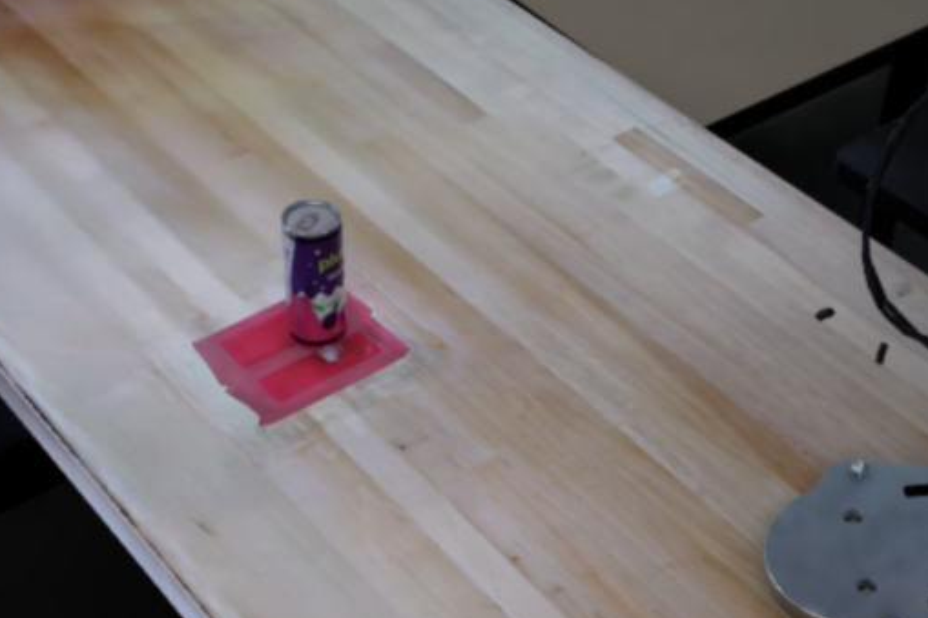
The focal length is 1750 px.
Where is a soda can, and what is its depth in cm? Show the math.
Pixel: (325, 288)
Endpoints: (309, 198), (318, 351)
Size in the image = √((318 - 309)² + (351 - 198)²) = 153 px
Real size ≈ 14.0 cm
Depth = focal length × real size / size in the image = 1750 × 14.0 / 153 = 160.1 cm
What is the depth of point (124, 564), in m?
2.360
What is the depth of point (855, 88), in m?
3.139
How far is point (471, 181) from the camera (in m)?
1.751
